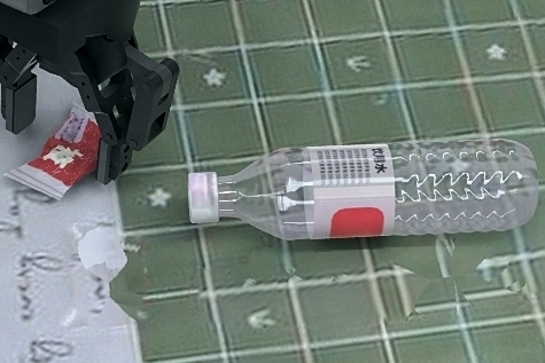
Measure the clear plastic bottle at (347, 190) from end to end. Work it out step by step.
Actual size ~ 19.8 cm
Endpoints: (219, 196), (537, 183)
Size in the image = sqrt((537 - 219)**2 + (196 - 183)**2) = 318 px
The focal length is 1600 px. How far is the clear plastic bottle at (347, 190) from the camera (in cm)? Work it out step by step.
Depth = focal length * actual size / size in the image = 1600 * 19.8 / 318 = 99.6 cm
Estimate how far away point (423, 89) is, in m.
1.099
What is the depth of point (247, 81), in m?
1.083
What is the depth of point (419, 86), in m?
1.100
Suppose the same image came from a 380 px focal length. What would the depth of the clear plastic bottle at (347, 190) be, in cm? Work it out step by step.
Depth = focal length * actual size / size in the image = 380 * 19.8 / 318 = 23.7 cm
